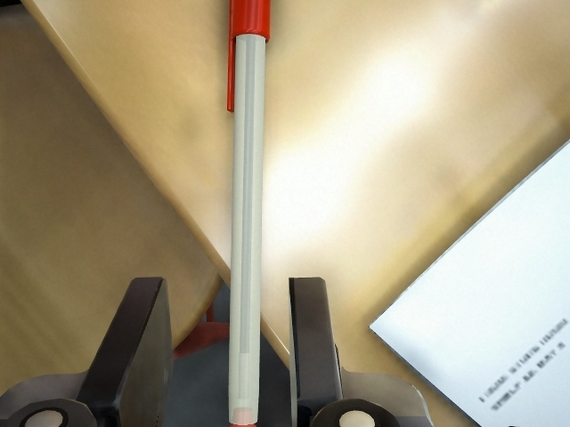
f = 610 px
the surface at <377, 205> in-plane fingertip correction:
right 0.04m and up 0.00m
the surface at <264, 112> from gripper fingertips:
0.07m
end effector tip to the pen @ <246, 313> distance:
0.04m
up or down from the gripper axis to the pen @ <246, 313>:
down
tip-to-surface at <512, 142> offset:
right 0.07m, up 0.02m and forward 0.06m
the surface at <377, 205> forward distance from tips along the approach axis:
0.05m
